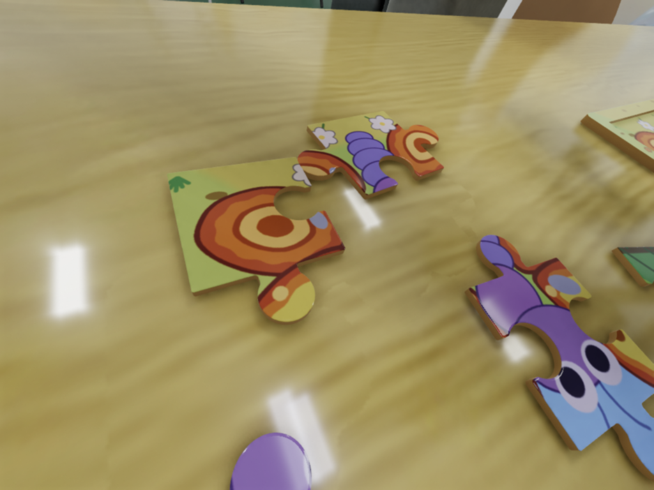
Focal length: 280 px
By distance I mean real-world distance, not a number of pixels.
straight-line distance the spot at [283, 281] to the spot at [319, 219] - 24 millimetres
straight-line distance the spot at [426, 155] to the spot at [266, 274] - 86 millimetres
straight-line distance the spot at [380, 157] to the spot at [315, 226] - 47 millimetres
depth order the spot at [626, 248] vs the spot at [315, 226] - farther - the spot at [626, 248]
the spot at [266, 274] camera distance - 72 millimetres
less depth (the spot at [426, 155] vs the spot at [283, 281]) - the spot at [283, 281]
depth at the spot at [319, 219] - 86 millimetres
